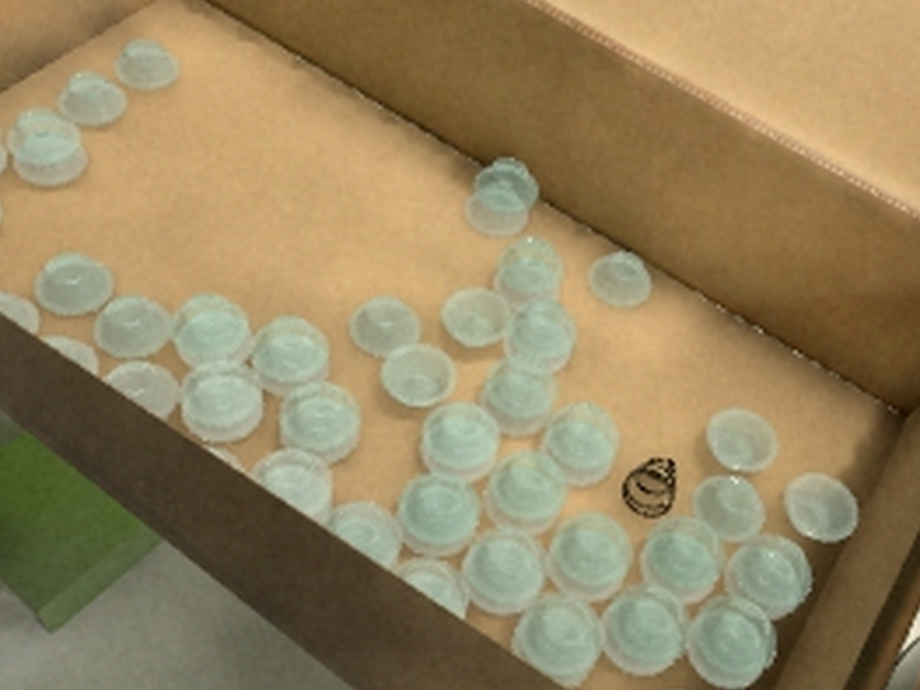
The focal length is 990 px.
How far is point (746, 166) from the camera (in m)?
0.18
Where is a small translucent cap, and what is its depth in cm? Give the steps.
Pixel: (568, 642)
Edges: (518, 633), (604, 633)
Size in the image = 604 - 518 = 86 px
Physical size ≈ 1.3 cm
Distance = focal length · physical size / size in the image = 990 · 1.3 / 86 = 15.0 cm
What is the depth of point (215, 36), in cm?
22.3
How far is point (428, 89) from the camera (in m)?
0.21
